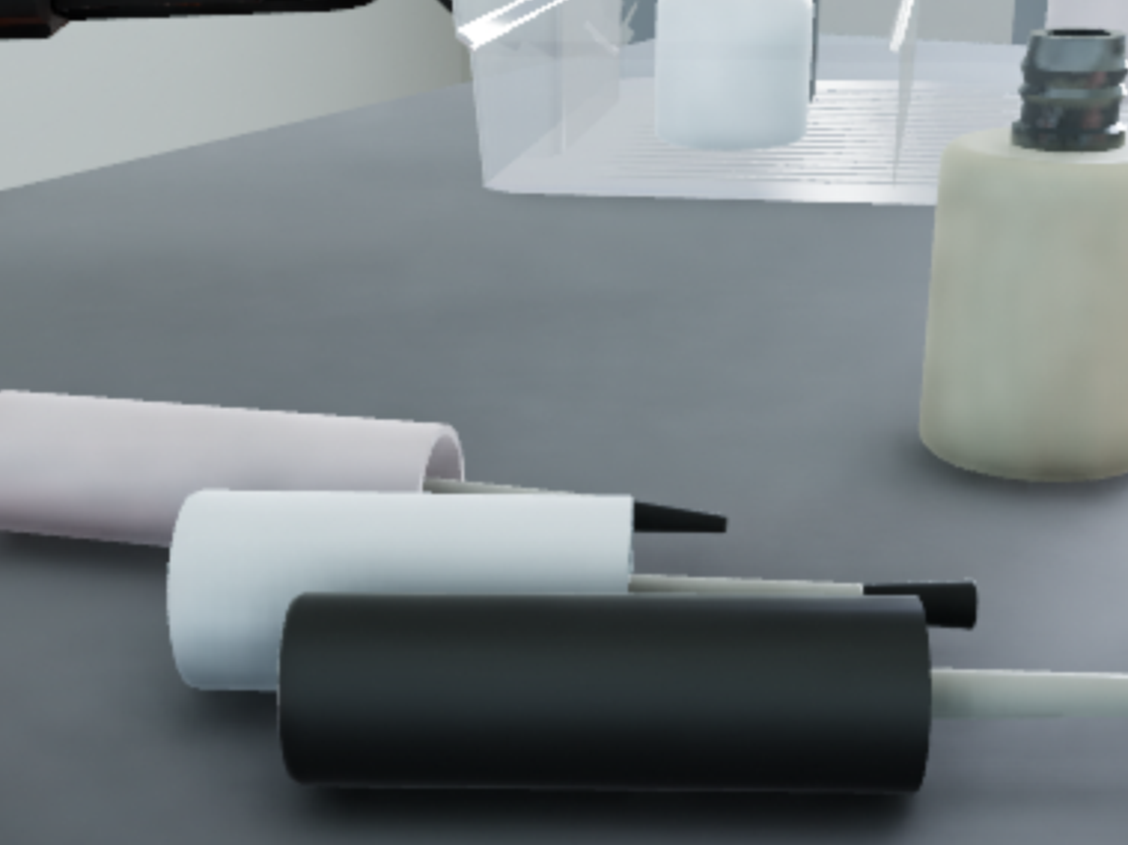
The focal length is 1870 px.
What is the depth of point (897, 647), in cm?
14.8
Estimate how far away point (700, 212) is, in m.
0.370
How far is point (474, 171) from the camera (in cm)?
41.4
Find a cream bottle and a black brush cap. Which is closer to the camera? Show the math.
Cream bottle: at (1019, 403), depth ≈ 22.1 cm
Black brush cap: at (641, 676), depth ≈ 14.8 cm
Compare the depths: 14.8 < 22.1
Closer to the camera: black brush cap
